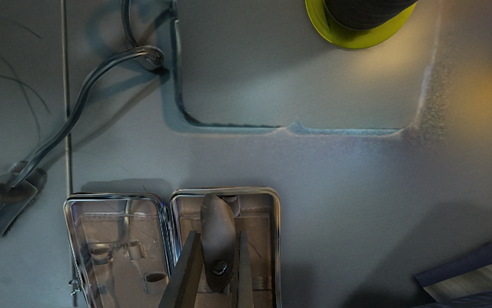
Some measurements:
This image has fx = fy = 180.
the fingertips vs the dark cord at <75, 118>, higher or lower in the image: Lower
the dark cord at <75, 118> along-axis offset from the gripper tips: 42 millimetres
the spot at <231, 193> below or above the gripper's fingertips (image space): Above
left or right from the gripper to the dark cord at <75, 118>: Left
